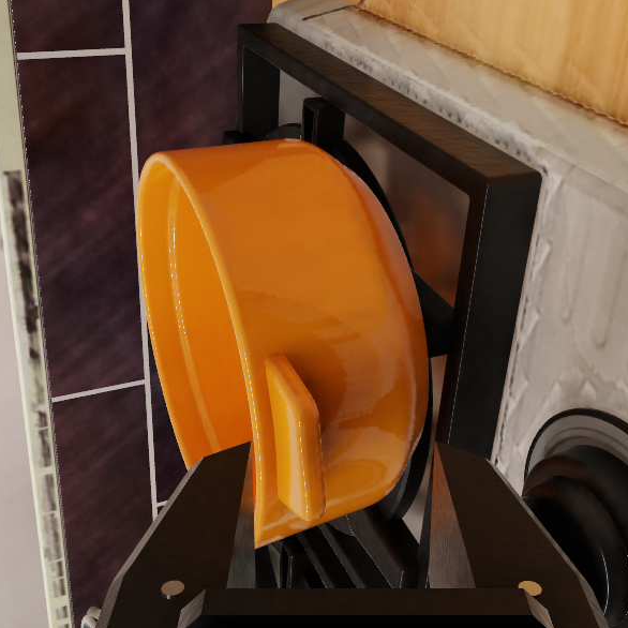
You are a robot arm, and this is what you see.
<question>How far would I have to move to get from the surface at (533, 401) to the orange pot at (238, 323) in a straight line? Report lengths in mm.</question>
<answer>68 millimetres</answer>
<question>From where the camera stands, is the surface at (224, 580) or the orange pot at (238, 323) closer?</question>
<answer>the surface at (224, 580)</answer>
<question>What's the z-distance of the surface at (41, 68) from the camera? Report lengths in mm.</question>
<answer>298 millimetres</answer>
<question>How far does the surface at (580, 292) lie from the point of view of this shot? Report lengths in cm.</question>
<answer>16.7 centimetres</answer>
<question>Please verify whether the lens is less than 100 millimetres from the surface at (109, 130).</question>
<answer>no</answer>
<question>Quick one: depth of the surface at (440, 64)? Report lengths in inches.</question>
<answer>8.3 inches</answer>
